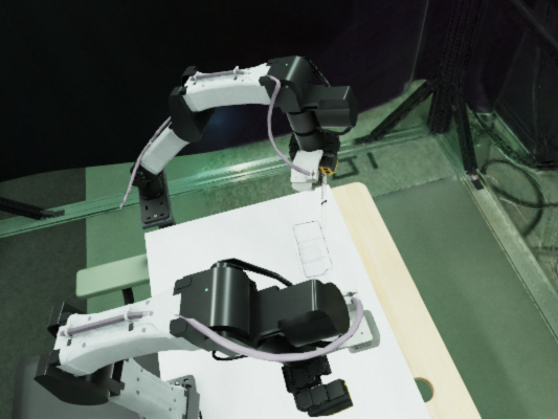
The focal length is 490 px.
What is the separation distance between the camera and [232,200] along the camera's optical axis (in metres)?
2.130

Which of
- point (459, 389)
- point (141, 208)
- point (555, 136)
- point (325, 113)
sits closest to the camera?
point (325, 113)

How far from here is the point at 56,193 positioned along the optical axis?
7.325 feet

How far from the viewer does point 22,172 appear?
2280 millimetres

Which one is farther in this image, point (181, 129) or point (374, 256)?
point (374, 256)

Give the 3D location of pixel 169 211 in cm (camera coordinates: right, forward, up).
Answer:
(-28.8, 126.5, -0.4)

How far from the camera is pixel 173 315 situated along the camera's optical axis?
50.6 centimetres

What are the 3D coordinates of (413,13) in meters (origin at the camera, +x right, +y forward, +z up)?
(0.563, 2.073, 0.826)

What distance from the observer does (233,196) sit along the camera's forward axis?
2144 mm

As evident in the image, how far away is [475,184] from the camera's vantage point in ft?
6.739

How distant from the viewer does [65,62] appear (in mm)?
1848

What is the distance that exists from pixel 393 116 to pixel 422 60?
0.454 meters

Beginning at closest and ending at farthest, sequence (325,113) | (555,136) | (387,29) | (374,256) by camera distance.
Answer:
(325,113) → (374,256) → (555,136) → (387,29)

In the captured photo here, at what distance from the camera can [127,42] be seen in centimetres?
182.3

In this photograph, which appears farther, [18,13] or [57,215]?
[57,215]

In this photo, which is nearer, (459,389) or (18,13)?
(459,389)

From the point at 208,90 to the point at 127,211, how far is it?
1.364 meters

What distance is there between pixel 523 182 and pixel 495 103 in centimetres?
40.6

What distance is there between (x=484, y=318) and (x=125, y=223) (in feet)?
4.810

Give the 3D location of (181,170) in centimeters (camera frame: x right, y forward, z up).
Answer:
(-45.6, 226.4, 18.4)

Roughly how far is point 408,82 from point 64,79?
5.164 ft

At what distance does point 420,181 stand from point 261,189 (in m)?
0.688

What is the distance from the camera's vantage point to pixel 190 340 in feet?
1.656
